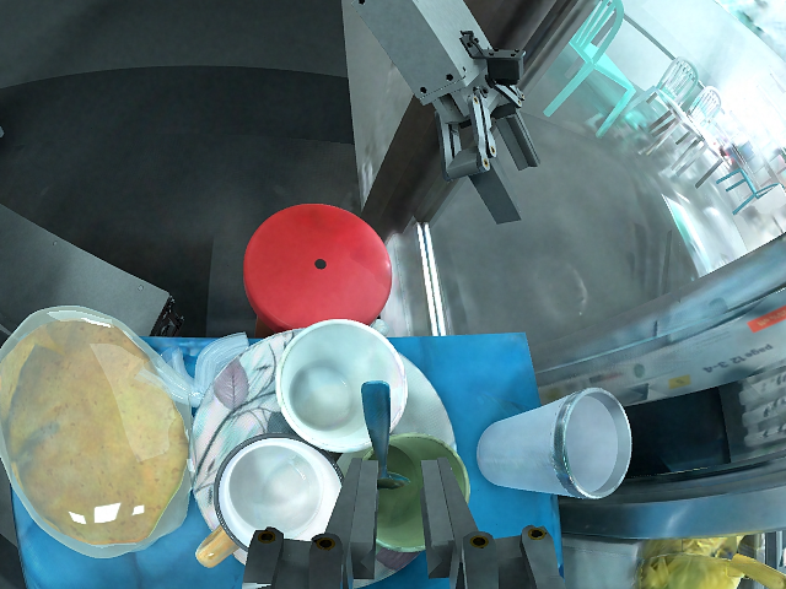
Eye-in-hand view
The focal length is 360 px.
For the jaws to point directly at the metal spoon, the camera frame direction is up.
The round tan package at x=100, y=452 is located 9.2 inches from the end effector's fingertips.
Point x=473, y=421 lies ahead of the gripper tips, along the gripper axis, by 7.4 inches.
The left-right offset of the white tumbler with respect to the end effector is 4.3 inches right.
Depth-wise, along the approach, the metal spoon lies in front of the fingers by 0.8 inches.
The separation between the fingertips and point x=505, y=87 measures 11.9 inches.
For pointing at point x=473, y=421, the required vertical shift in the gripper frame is down.
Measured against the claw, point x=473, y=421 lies right.
